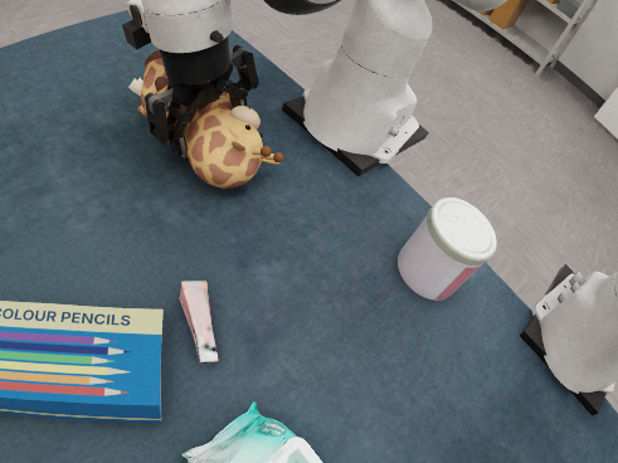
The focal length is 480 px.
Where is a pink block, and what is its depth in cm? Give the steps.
Position in the image: (204, 340)
Opposite edges: (191, 280), (203, 364)
Apparent size = √((203 - 191)² + (364 - 280)²) = 85 px
Actual size ≈ 8.7 cm
Depth = focal length · actual size / apparent size = 480 · 8.7 / 85 = 49.1 cm
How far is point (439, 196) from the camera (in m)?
1.906
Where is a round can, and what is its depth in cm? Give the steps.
Position in the image: (423, 273)
Opposite edges: (406, 242), (459, 287)
Apparent size = √((459 - 406)² + (287 - 242)²) = 70 px
Actual size ≈ 8.9 cm
Depth = focal length · actual size / apparent size = 480 · 8.9 / 70 = 61.0 cm
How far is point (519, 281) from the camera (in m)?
1.762
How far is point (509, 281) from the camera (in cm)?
174.5
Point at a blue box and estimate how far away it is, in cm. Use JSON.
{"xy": [74, 374], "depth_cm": 38.3}
